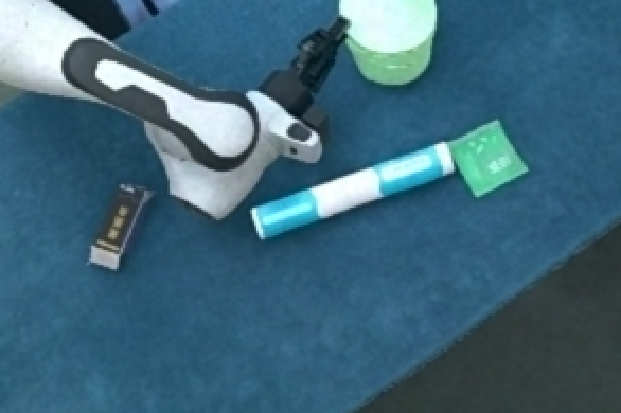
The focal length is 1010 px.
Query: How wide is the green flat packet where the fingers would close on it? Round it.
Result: about 9 centimeters
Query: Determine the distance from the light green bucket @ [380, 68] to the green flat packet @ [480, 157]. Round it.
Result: about 20 centimeters
